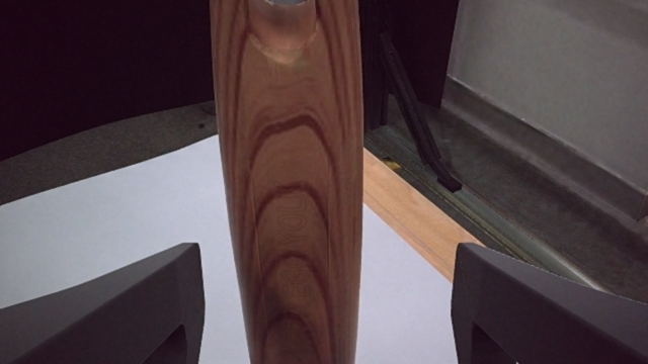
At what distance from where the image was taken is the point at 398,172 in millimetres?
1745

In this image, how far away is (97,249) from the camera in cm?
62.4

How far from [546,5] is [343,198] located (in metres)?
1.670

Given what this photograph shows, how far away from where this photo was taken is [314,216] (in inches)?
4.15

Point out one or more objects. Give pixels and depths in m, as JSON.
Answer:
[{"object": "kitchen utensil", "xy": [301, 84], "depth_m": 0.092}]

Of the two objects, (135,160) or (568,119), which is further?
(135,160)

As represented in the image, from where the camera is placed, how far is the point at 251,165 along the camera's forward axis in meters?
0.100

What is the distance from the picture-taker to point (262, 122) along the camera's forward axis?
0.095 metres

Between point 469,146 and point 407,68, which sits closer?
point 469,146

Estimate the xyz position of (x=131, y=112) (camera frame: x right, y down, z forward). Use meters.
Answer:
(-0.575, -0.207, 1.945)

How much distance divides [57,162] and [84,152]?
0.078 metres

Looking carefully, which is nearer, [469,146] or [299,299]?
[299,299]

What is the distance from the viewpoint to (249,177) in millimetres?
102

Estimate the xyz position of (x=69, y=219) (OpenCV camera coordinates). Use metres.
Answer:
(-0.257, 0.038, 0.659)

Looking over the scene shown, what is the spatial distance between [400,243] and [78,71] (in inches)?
56.57

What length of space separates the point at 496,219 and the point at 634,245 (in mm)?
318

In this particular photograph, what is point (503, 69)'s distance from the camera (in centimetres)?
181.5

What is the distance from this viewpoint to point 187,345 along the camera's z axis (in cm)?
9.6
